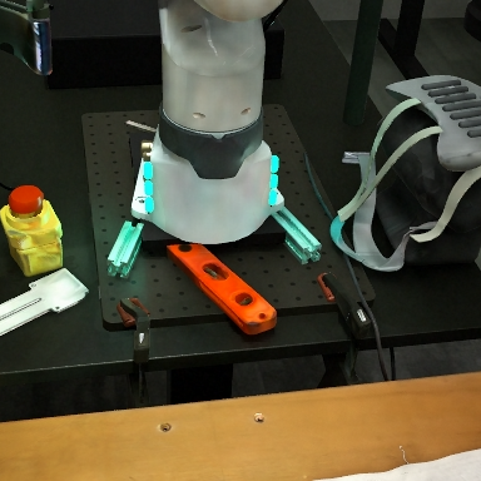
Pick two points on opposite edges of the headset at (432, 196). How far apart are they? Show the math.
Actual size ≈ 22.4 cm
Endpoints: (405, 264), (477, 85)
Apparent size = √((477 - 405)² + (264 - 85)²) = 193 px
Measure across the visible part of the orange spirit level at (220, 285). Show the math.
Actual size ≈ 4.0 cm
Endpoints: (209, 297), (233, 273)
Apparent size = √((233 - 209)² + (297 - 273)²) = 34 px
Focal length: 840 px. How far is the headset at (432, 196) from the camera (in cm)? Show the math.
Distance from the camera = focal length × actual size / apparent size = 840 × 22.4 / 193 = 97.5 cm
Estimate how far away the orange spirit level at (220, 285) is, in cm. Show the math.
Distance from the camera = focal length × actual size / apparent size = 840 × 4.0 / 34 = 98.8 cm
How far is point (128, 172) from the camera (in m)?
1.14
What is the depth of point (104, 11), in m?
1.37
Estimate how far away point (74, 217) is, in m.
1.07
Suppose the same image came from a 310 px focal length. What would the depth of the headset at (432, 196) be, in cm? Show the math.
Distance from the camera = focal length × actual size / apparent size = 310 × 22.4 / 193 = 36.0 cm
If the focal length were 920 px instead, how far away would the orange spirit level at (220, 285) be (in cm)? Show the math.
Distance from the camera = focal length × actual size / apparent size = 920 × 4.0 / 34 = 108.2 cm
